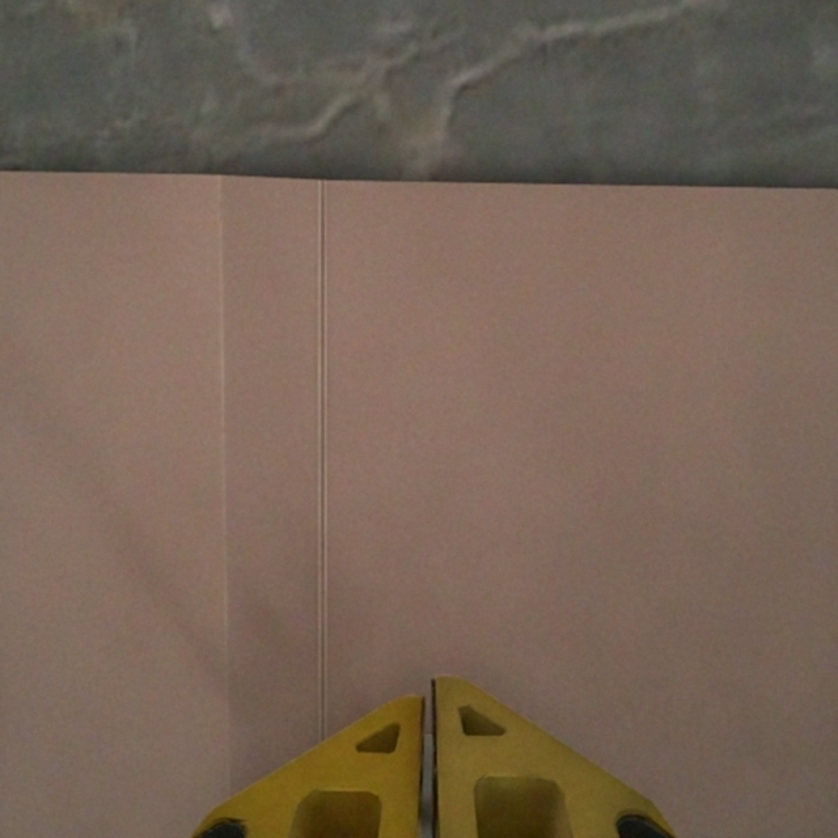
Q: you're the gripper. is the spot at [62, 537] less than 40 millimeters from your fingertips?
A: Nope.
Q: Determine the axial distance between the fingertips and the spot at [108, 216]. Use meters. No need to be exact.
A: Roughly 0.06 meters.
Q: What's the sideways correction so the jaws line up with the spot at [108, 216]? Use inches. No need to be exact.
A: Left 2 inches.
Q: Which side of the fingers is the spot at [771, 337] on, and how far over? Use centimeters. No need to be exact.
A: Right 7 centimeters.
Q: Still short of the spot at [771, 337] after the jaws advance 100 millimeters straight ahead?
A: Nope.
